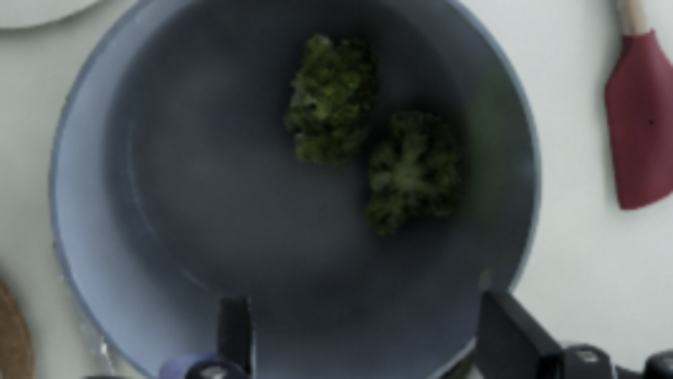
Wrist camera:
Along its longest axis, the broccoli floret seen at column 347, row 77 measures 6.6 cm.
In reality, the broccoli floret seen at column 347, row 77 is 4.0 cm wide.
The estimated distance from the broccoli floret seen at column 347, row 77 to the red spatula seen at column 641, row 84 is 19.9 cm.
